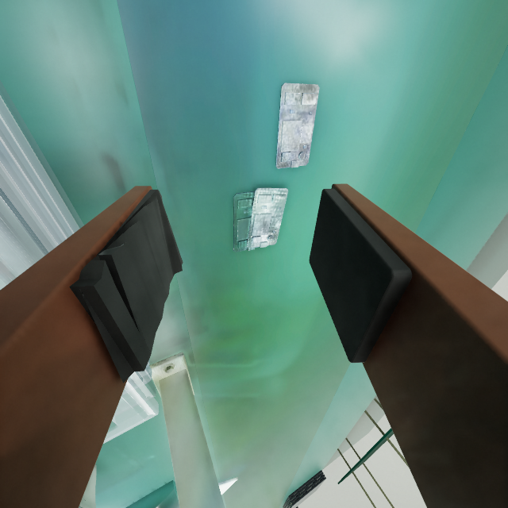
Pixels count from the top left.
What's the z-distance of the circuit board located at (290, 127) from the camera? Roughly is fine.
7 inches
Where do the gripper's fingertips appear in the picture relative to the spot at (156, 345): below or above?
above
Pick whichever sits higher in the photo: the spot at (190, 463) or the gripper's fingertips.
the gripper's fingertips
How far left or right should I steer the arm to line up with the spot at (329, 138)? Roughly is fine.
right: 3 inches
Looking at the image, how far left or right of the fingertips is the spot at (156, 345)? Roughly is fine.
left: 4 inches
